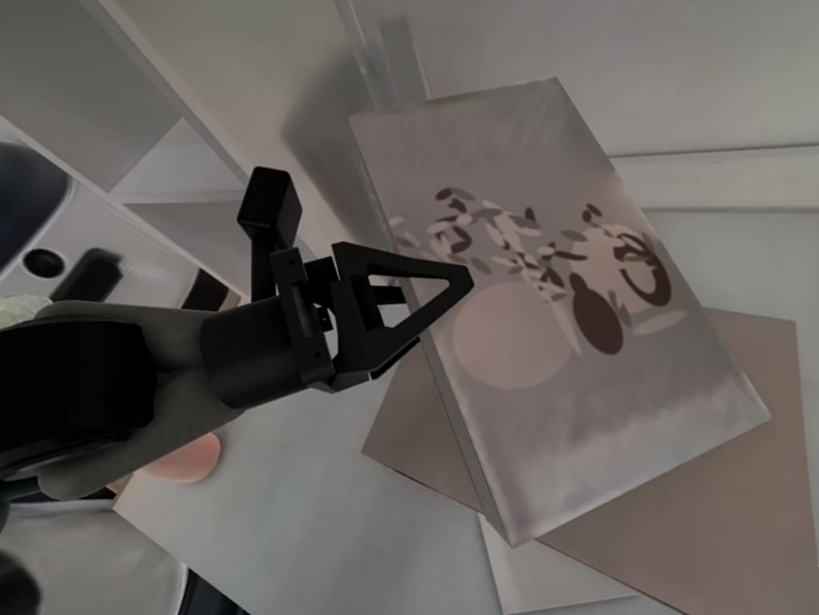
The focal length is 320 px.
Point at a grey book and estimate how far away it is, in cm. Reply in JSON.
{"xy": [542, 393], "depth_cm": 16.8}
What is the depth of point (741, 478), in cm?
22.7
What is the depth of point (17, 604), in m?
0.60
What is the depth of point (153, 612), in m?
0.79
